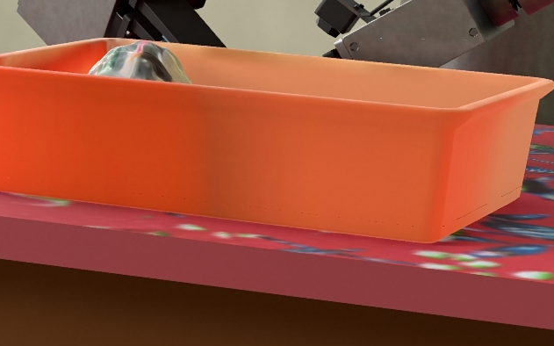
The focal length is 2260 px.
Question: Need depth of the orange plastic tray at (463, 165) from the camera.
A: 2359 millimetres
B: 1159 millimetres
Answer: B: 1159 millimetres

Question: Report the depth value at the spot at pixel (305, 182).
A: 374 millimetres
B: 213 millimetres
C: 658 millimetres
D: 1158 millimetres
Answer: D: 1158 millimetres

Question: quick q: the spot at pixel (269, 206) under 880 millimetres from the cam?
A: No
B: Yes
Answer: A: No

